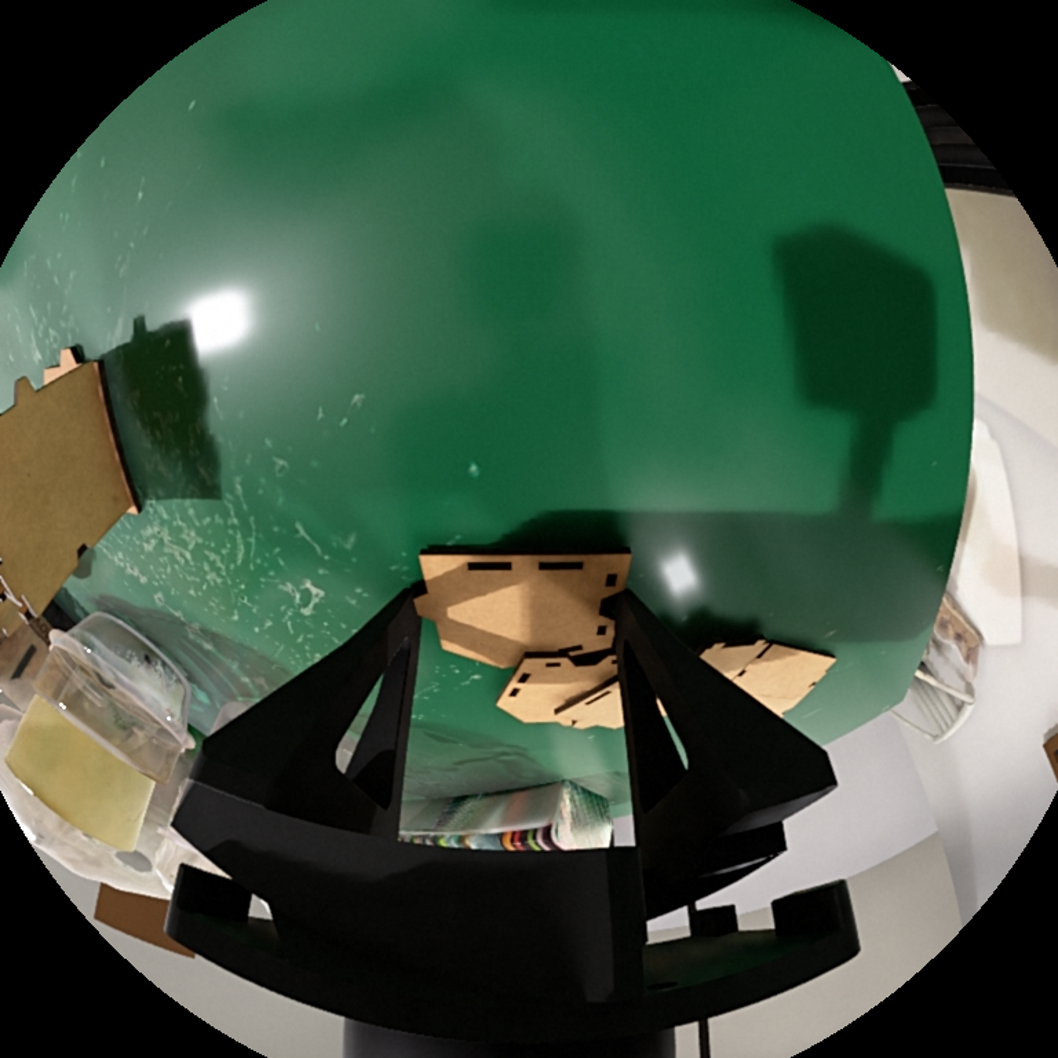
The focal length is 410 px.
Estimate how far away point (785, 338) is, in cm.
7.1
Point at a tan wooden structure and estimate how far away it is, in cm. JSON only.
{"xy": [84, 486], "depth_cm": 6.8}
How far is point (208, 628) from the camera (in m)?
0.135
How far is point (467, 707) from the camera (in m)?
0.161
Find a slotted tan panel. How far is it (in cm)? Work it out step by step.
Pixel: (482, 605)
Edges: (416, 608), (600, 607)
Size in the image = sqrt((600 - 416)^2 + (608 - 607)^2) = 184 px
Real size: about 5.4 cm
Distance from the camera = focal length * real size / size in the image = 410 * 5.4 / 184 = 12.0 cm
